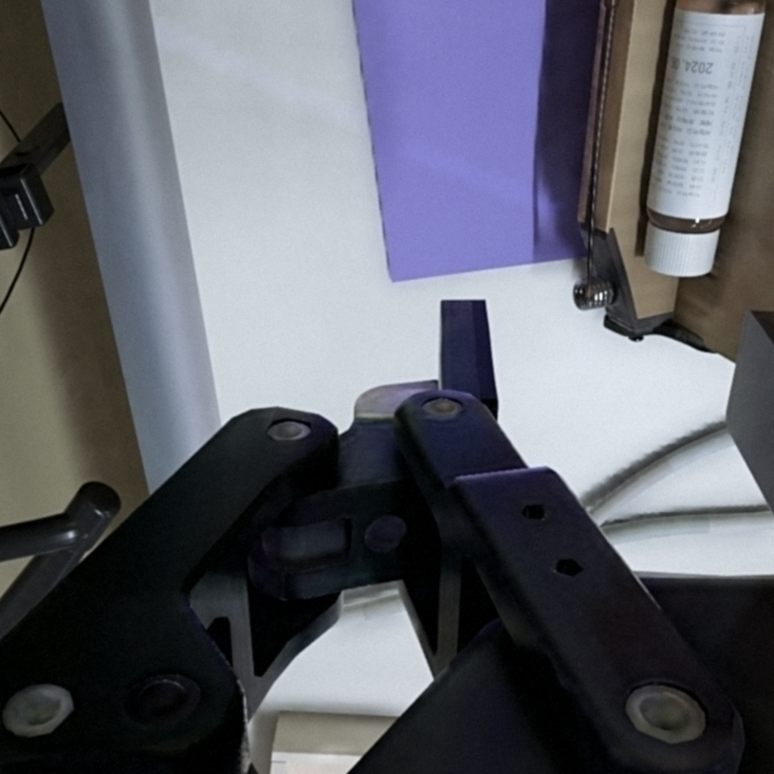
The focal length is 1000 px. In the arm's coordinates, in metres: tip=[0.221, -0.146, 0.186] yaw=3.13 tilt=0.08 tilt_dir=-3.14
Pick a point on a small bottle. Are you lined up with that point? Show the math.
Small bottle: at (708, 74)
Where the gripper would land: (474, 120)
Gap right in the image ≈ 0.057 m
Gap up in the image ≈ 0.024 m
Image right, in the arm's axes = (cos(yaw), sin(yaw)) = (cos(3.13), sin(3.13)) = (-1.000, 0.012)
Image up, in the arm's axes = (-sin(yaw), cos(yaw)) = (-0.012, -1.000)
Move = gap right × image right + gap up × image up = 0.057 × (-1.000, 0.012) + 0.024 × (-0.012, -1.000) = (-0.057, -0.023) m
New position = tip + move = (0.221, -0.146) + (-0.057, -0.023) = (0.164, -0.169) m
Distance to move = √((-0.057)² + (-0.023)²) = 0.061 m
Lined up (within 0.02 m)? 0.061 ≥ 0.02, so no
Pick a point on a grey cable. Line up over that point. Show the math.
Grey cable: at (657, 531)
Where the gripper would land: (474, 120)
Gap right in the image ≈ 0.083 m
Gap up in the image ≈ -0.159 m
Image right, in the arm's axes = (cos(yaw), sin(yaw)) = (cos(3.13), sin(3.13)) = (-1.000, 0.012)
Image up, in the arm's axes = (-sin(yaw), cos(yaw)) = (-0.012, -1.000)
Move = gap right × image right + gap up × image up = 0.083 × (-1.000, 0.012) + (-0.159) × (-0.012, -1.000) = (-0.081, 0.160) m
New position = tip + move = (0.221, -0.146) + (-0.081, 0.160) = (0.140, 0.014) m
Distance to move = √((-0.081)² + 0.160²) = 0.179 m
Lined up already (within 0.02 m)? 0.179 ≥ 0.02, so no
